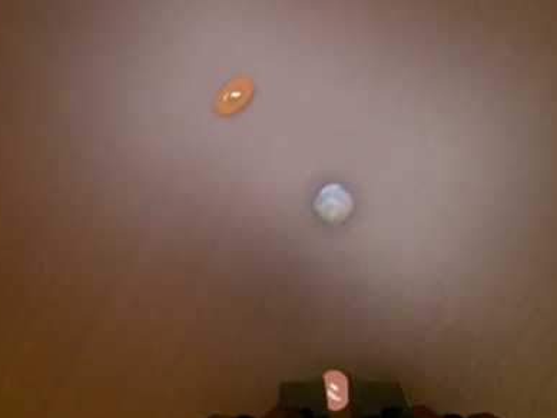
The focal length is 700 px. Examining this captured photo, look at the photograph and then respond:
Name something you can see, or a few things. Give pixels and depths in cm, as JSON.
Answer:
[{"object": "small white pebble", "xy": [334, 196], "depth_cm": 27.7}]

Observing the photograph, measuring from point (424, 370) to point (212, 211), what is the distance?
0.11 metres

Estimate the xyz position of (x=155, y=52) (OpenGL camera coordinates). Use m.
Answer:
(-0.050, 0.064, -0.288)

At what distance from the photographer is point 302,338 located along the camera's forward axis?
0.28 meters

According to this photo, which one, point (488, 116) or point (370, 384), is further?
point (488, 116)

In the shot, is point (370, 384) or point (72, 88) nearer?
point (370, 384)

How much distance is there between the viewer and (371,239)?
0.28 meters

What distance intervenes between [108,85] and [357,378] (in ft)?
0.53

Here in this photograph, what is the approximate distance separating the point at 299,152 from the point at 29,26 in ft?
0.40

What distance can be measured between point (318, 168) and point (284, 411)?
149mm

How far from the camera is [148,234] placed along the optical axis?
288 mm

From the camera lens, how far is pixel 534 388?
0.28m

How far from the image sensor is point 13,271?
290mm

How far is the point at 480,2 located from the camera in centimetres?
28.1

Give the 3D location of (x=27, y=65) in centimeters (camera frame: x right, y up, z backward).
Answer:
(-10.3, 5.9, -29.1)

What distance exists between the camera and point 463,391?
0.28m

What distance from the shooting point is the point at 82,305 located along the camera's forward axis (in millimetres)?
289

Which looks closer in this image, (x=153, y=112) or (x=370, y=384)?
(x=370, y=384)
